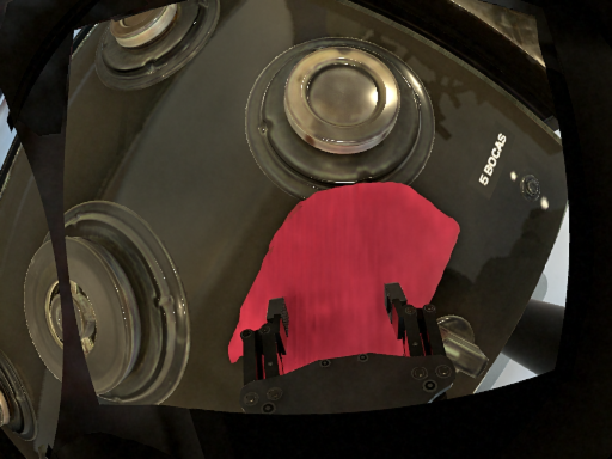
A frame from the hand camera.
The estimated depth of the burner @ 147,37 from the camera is 213 millimeters.
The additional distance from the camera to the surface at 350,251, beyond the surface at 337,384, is 82 millimeters.
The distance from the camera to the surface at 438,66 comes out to 219 millimeters.
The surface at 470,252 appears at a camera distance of 210 millimeters.
